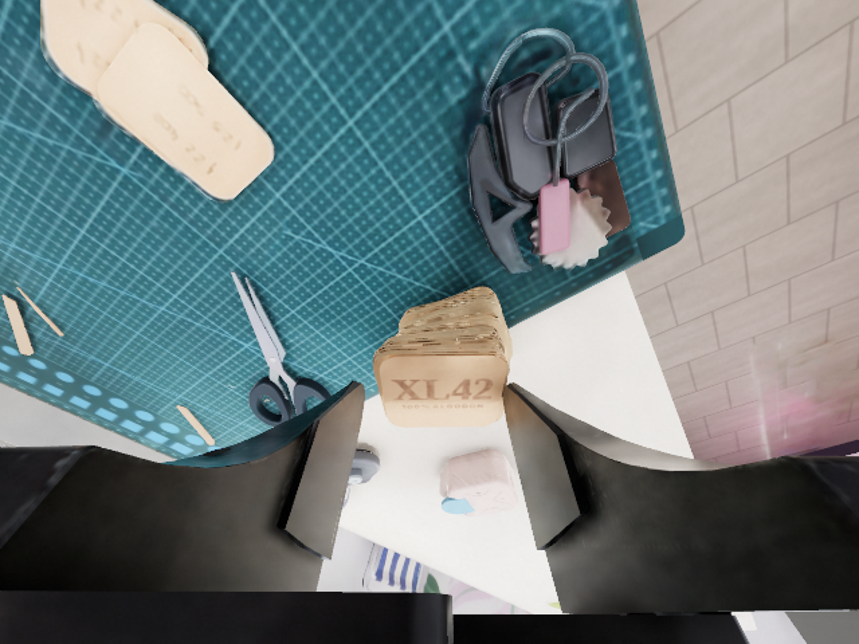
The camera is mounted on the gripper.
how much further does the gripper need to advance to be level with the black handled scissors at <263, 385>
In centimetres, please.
3.9 centimetres
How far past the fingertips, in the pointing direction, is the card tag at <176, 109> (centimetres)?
6.7 centimetres
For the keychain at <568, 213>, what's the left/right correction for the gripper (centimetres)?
right: 6.2 centimetres
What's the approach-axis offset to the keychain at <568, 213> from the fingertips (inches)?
2.0 inches
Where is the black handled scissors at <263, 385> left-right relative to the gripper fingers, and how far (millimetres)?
left: 123 millimetres
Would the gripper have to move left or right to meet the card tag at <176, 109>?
left
